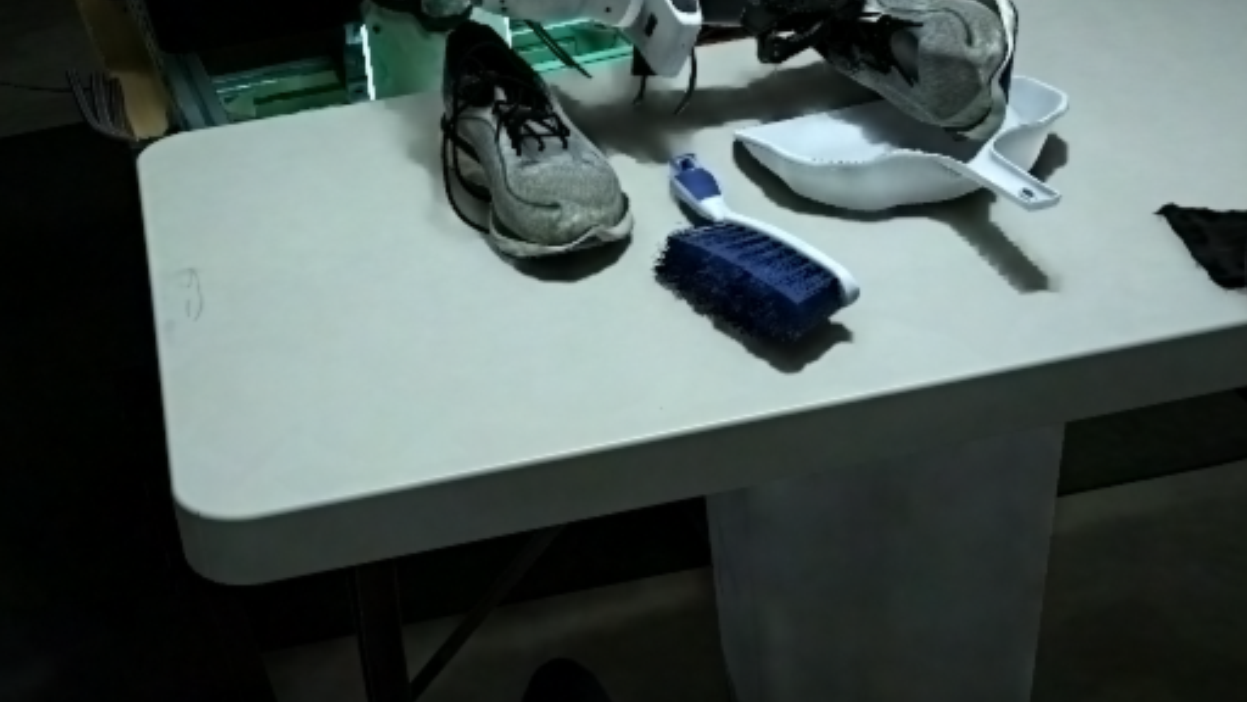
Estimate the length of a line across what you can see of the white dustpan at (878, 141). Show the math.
Physical size: about 23.4 cm
Endpoints: (738, 139), (1042, 144)
Size in pixels = sqrt((1042 - 738)^2 + (144 - 139)^2) = 304 px
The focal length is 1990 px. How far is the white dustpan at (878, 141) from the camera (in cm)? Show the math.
Depth = focal length * physical size / size in pixels = 1990 * 23.4 / 304 = 153.2 cm
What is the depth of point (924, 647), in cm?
211.0
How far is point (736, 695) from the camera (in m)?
2.270
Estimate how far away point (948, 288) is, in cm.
142.5
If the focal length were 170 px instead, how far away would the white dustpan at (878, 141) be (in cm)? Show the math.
Depth = focal length * physical size / size in pixels = 170 * 23.4 / 304 = 13.1 cm
